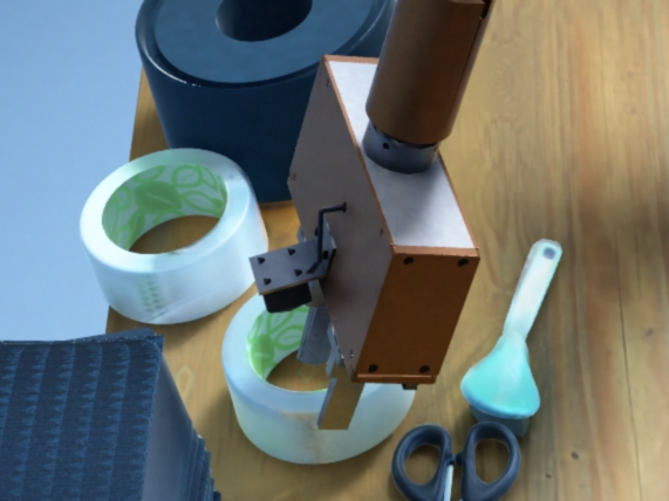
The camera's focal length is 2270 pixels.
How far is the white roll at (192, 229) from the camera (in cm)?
133.9
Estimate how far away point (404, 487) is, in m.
1.205
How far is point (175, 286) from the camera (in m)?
1.313
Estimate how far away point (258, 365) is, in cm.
127.6
